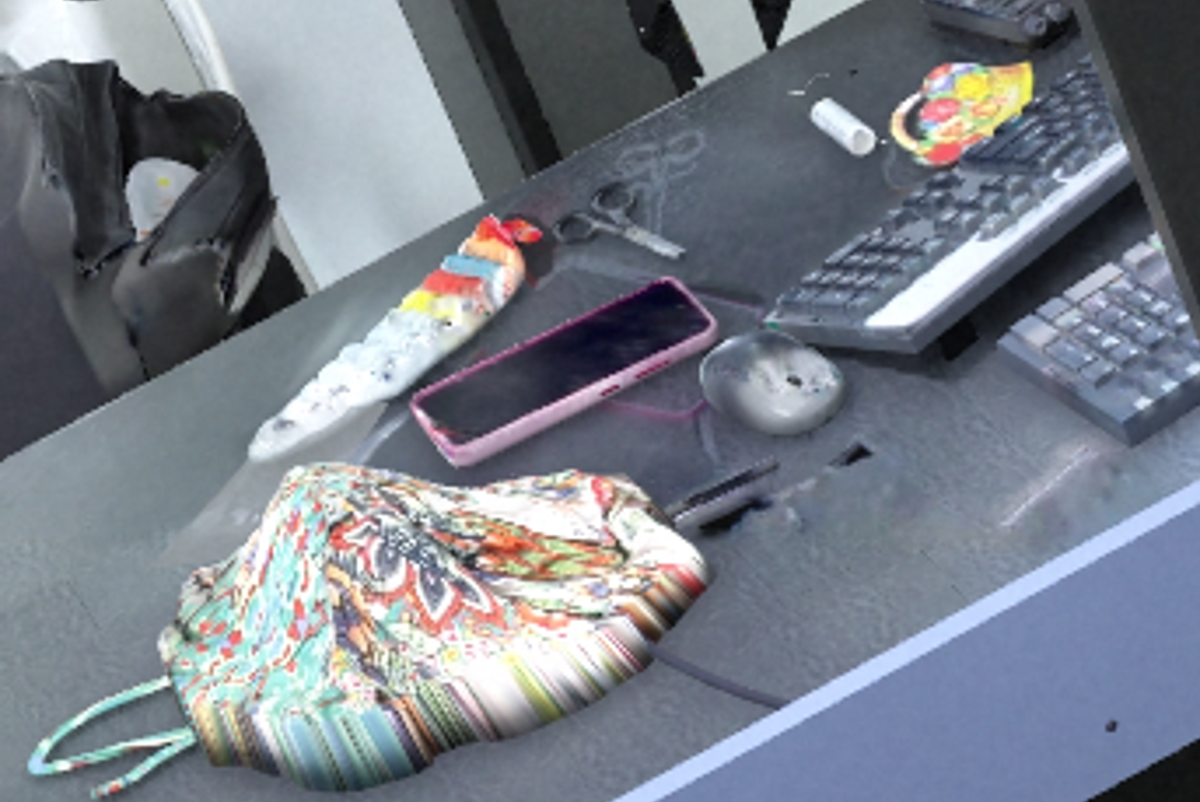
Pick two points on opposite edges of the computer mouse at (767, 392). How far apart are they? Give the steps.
Real size ≈ 5.9 cm
Edges: (751, 426), (794, 340)
Size in the image = √((794 − 751)² + (426 − 340)²) = 96 px
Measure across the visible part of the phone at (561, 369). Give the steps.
Real size ≈ 18.0 cm
Edges: (430, 435), (699, 301)
Size in the image = √((699 − 430)² + (435 − 301)²) = 301 px
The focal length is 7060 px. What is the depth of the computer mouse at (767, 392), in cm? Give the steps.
Distance = focal length × real size ÷ size in the image = 7060 × 5.9 ÷ 96 = 433.9 cm
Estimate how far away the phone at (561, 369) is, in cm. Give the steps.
Distance = focal length × real size ÷ size in the image = 7060 × 18.0 ÷ 301 = 422.2 cm
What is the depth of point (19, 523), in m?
4.293
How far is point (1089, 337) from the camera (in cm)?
403.2
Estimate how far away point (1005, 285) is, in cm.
415.5
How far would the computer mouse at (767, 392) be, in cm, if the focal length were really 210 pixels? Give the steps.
Distance = focal length × real size ÷ size in the image = 210 × 5.9 ÷ 96 = 12.9 cm
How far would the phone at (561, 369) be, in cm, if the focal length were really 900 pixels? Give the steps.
Distance = focal length × real size ÷ size in the image = 900 × 18.0 ÷ 301 = 53.8 cm
